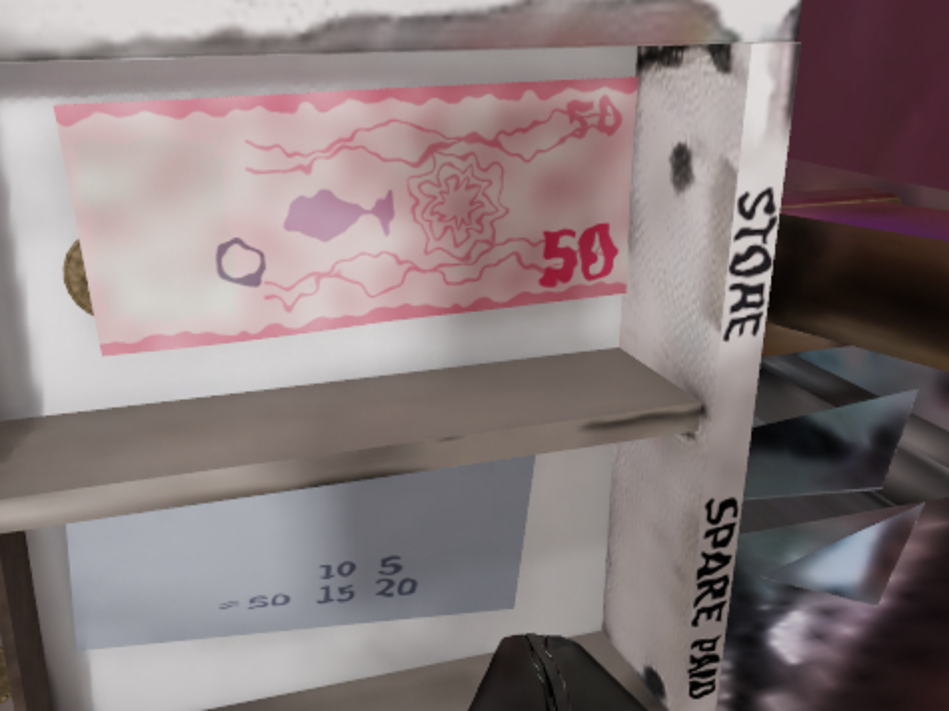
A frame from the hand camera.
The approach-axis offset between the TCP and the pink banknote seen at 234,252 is 19.2 cm.
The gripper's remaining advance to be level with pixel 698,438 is 18.4 cm.
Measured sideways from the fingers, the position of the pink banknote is 6.8 cm left.
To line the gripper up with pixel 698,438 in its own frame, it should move 6.3 cm right and 5.4 cm down.
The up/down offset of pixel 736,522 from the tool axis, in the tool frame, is 8.0 cm down.
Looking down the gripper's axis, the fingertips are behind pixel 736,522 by 18.2 cm.
